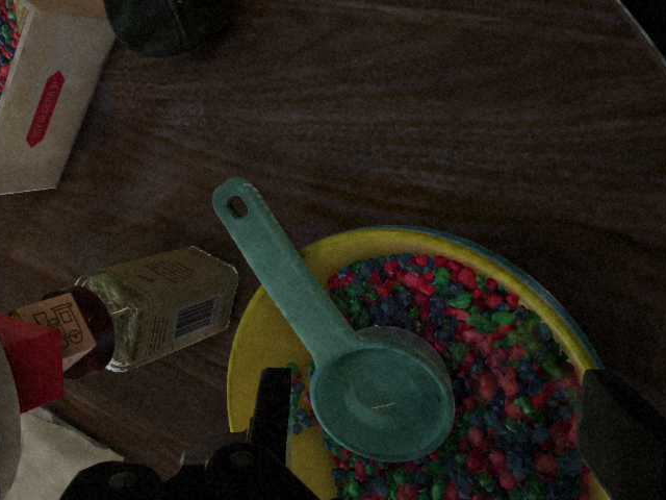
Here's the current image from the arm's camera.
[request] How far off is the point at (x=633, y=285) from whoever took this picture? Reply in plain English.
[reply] It's about 0.296 meters away.
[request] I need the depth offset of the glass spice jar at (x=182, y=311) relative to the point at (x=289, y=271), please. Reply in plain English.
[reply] Roughly 0.085 meters farther from the camera.
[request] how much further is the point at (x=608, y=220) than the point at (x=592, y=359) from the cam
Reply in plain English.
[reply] I'd say 0.053 meters.
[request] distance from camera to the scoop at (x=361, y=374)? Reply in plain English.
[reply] I'd estimate 0.330 meters.
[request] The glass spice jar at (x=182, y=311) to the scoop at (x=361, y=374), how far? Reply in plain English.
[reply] Somewhere around 0.106 meters.
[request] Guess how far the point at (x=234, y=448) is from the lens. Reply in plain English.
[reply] Roughly 0.116 meters from the viewpoint.
